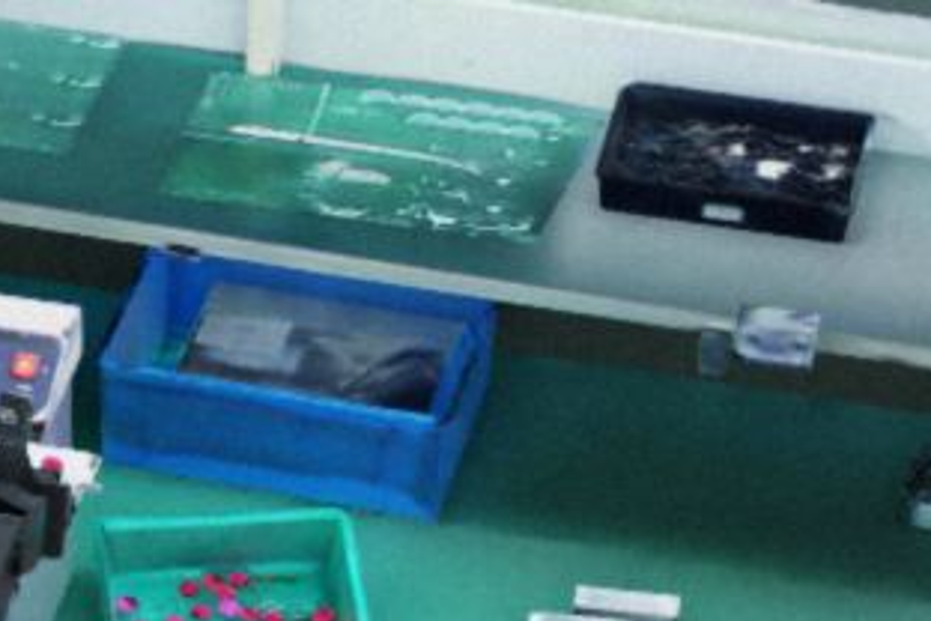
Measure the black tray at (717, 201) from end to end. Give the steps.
Physical size ≈ 24.5 cm
Opposite edges: (602, 142), (861, 179)
Apparent size = √((861 − 602)² + (179 − 142)²) = 262 px
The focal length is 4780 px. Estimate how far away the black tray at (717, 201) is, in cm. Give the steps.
Depth = focal length × physical size / apparent size = 4780 × 24.5 / 262 = 447.0 cm
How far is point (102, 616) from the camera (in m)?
4.290
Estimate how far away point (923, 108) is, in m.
4.413
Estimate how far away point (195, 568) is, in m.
4.428
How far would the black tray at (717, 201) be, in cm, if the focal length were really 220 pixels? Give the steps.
Depth = focal length × physical size / apparent size = 220 × 24.5 / 262 = 20.6 cm
